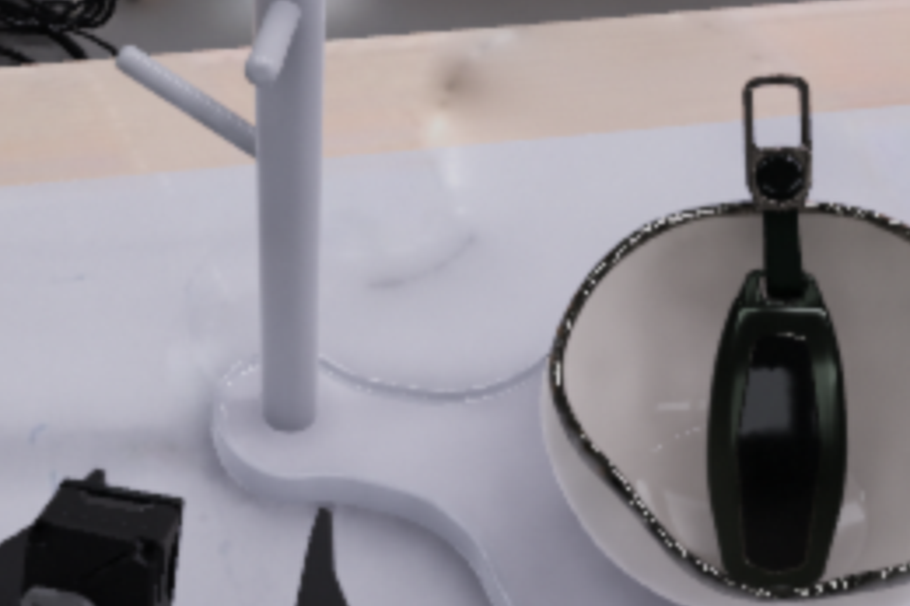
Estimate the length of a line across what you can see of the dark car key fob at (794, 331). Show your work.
Real span: about 3.4 cm
Edges: (721, 331), (835, 331)
Span in pixels = 835 - 721 = 114 px
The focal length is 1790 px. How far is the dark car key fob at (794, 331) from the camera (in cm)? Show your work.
Distance from the camera = focal length * real span / span in pixels = 1790 * 3.4 / 114 = 53.4 cm
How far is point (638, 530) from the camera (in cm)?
49.5
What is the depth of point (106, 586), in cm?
33.3
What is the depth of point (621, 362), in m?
0.584
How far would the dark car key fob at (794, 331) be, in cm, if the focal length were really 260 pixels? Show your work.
Distance from the camera = focal length * real span / span in pixels = 260 * 3.4 / 114 = 7.8 cm
